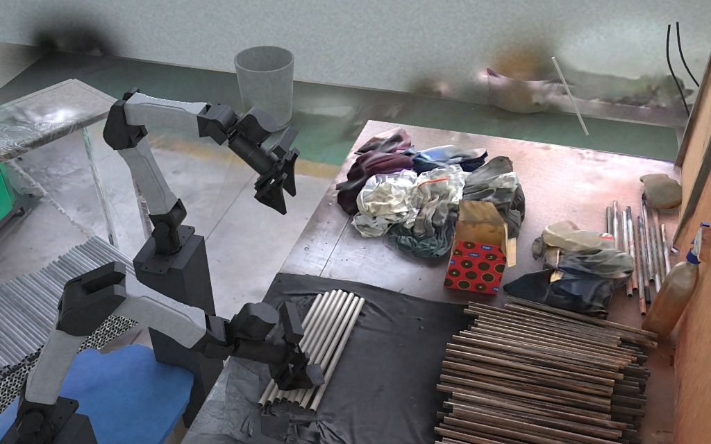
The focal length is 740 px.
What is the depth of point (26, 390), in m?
1.40
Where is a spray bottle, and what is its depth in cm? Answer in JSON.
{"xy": [671, 299], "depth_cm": 163.1}
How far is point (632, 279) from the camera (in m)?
1.87
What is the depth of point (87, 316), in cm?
128.3
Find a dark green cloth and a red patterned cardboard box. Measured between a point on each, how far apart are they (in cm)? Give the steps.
Dark green cloth: pixel (428, 243), depth: about 193.5 cm
Red patterned cardboard box: pixel (482, 266), depth: about 179.0 cm
Offset in the image plane: about 12.9 cm
Depth offset = 193.5 - 179.0 = 14.5 cm
Total distance = sqrt(offset in the image plane^2 + depth offset^2) = sqrt(12.9^2 + 14.5^2) = 19.4 cm
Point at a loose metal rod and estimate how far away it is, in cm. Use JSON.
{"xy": [648, 301], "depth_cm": 181.5}
